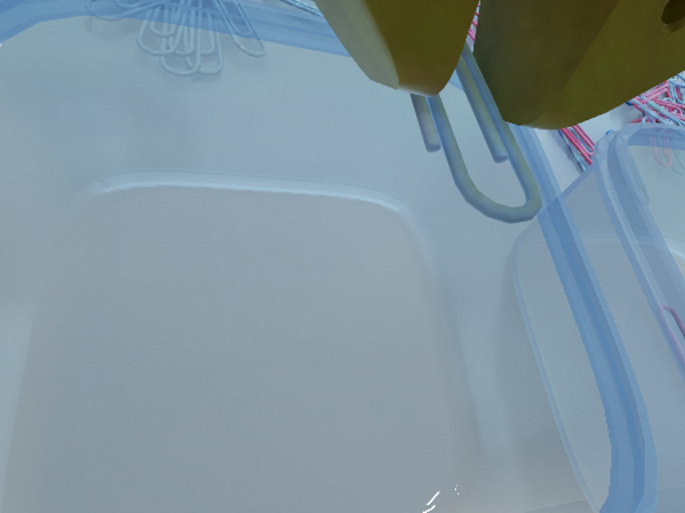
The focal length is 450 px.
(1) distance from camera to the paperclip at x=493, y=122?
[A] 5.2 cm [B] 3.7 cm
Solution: B
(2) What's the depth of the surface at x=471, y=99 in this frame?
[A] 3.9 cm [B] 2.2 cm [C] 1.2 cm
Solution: A
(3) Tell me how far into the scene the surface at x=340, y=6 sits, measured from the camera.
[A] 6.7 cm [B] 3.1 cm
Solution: B
